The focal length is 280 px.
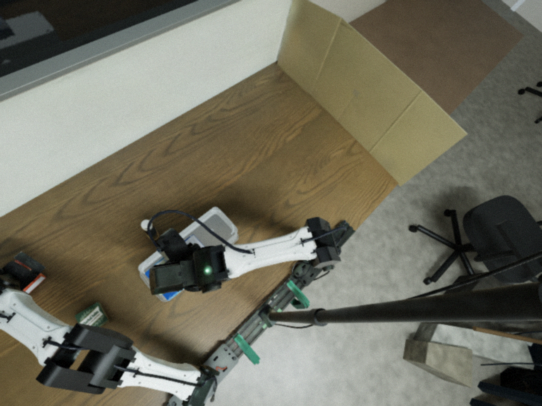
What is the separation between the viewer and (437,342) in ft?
5.28

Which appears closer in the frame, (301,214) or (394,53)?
(301,214)

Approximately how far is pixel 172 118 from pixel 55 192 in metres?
0.47

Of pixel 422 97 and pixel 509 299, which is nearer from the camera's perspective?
pixel 509 299

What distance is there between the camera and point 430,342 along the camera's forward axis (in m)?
1.60

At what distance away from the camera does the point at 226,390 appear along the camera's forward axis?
1.44 m

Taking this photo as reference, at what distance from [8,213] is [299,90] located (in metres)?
1.18

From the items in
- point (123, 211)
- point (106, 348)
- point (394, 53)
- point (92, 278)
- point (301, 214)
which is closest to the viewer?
point (106, 348)

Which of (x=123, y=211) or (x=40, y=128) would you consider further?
(x=123, y=211)

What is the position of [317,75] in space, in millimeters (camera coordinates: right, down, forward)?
(201, -557, 1219)

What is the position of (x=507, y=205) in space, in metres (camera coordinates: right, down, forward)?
(1.414, 0.015, 1.678)

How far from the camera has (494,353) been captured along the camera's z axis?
5.449 feet

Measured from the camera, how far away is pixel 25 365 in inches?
29.11

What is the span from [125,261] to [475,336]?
1953 mm

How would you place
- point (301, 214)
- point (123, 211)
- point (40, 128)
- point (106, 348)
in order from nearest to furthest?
1. point (106, 348)
2. point (40, 128)
3. point (123, 211)
4. point (301, 214)

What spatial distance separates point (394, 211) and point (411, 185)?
302mm

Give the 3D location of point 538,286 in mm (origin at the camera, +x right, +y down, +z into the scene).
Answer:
(151, 47, 158)

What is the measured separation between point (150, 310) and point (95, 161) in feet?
1.77

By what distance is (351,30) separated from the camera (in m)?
1.01

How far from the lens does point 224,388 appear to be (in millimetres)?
1442

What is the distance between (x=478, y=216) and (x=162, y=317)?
67.46 inches

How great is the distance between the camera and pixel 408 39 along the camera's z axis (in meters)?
1.63

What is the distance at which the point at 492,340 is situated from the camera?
1.69 m
